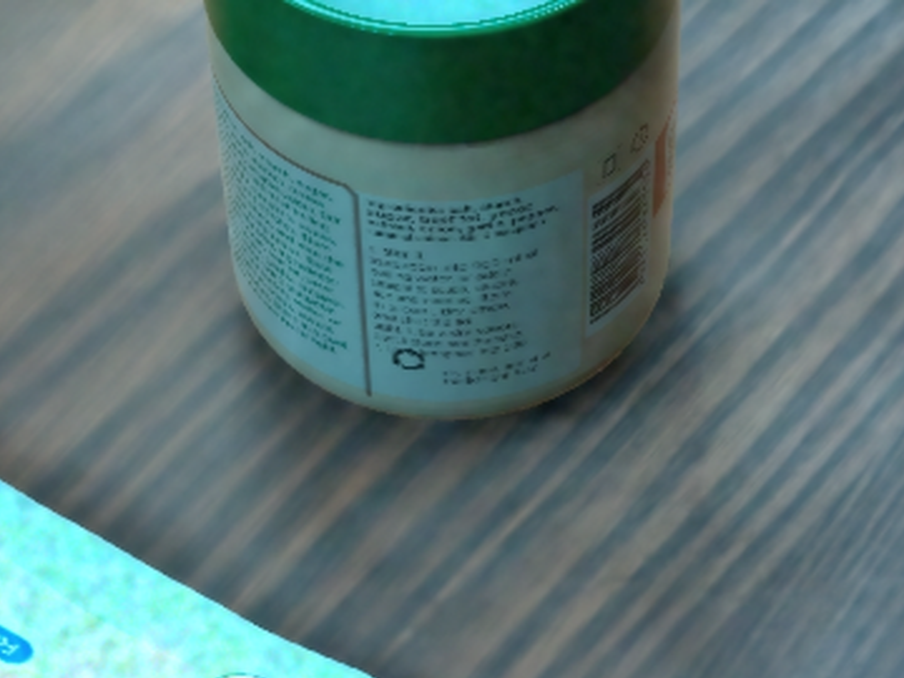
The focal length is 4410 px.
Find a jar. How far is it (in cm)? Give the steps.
Position in the image: (556, 204)
Edges: (228, 220), (672, 206)
Apparent span = sqrt((672 - 228)^2 + (220 - 206)^2) = 444 px
Actual span ≈ 6.4 cm
Distance from the camera = focal length * actual span / apparent span = 4410 * 6.4 / 444 = 63.6 cm
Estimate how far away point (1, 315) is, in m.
0.663
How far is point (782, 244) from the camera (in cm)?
66.7
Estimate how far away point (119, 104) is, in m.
0.690
